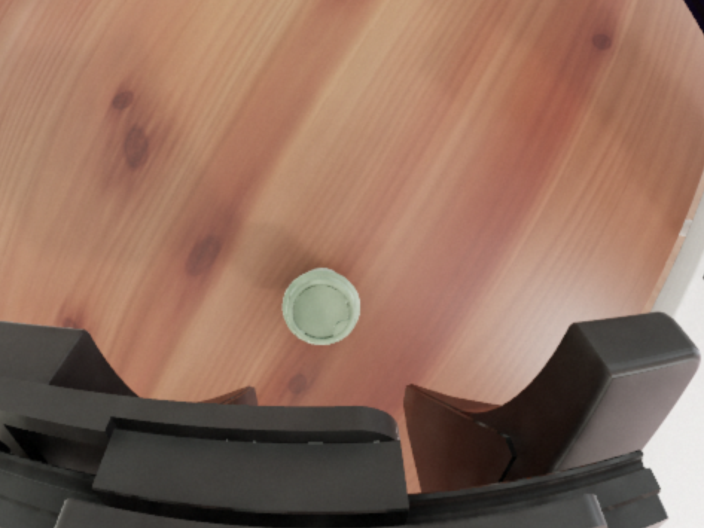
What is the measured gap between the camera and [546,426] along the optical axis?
0.193ft

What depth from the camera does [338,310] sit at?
195mm

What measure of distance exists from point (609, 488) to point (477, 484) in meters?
0.05

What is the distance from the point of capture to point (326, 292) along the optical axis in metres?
0.19

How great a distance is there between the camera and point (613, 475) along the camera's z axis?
4.0 cm

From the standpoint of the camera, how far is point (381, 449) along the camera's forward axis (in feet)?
0.13

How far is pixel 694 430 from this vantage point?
0.26m

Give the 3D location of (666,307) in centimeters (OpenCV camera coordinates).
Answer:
(22.1, 3.5, 24.9)

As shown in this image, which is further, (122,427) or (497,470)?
(497,470)

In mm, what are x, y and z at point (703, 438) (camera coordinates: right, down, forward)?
(301, 154, 265)

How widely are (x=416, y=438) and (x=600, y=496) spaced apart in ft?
0.35

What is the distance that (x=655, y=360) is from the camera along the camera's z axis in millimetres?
46

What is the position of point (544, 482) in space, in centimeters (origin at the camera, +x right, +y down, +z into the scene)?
(2.1, 2.4, 4.0)

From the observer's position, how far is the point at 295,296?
0.19 metres

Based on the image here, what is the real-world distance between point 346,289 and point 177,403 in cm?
15.3

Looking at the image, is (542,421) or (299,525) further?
(542,421)

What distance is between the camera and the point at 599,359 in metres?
0.05

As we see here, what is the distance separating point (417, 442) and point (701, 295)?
24.9cm

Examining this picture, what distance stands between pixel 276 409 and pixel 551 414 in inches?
1.65
